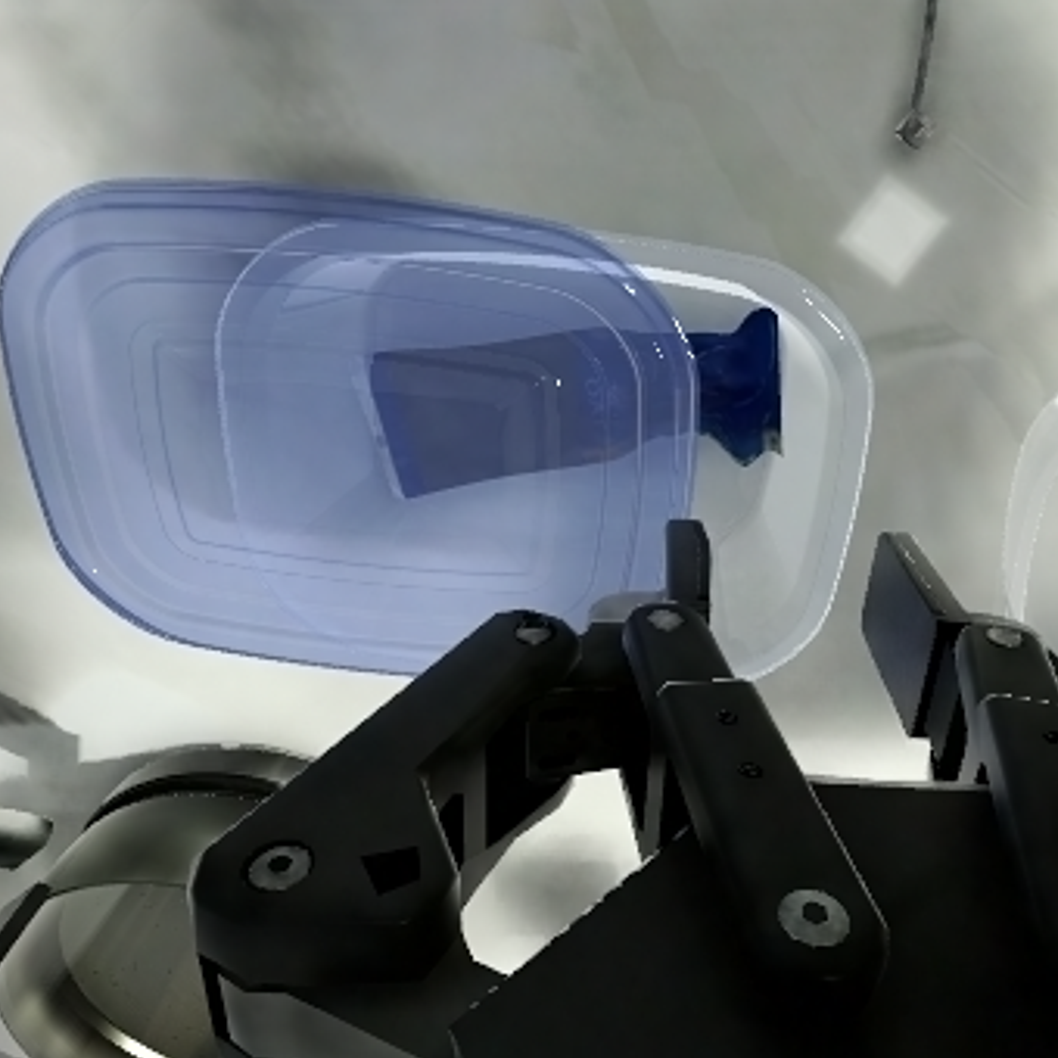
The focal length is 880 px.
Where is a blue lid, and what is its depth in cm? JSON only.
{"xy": [287, 340], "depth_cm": 19.7}
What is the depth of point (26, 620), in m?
0.325
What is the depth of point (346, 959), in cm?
7.6
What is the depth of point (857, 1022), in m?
0.071
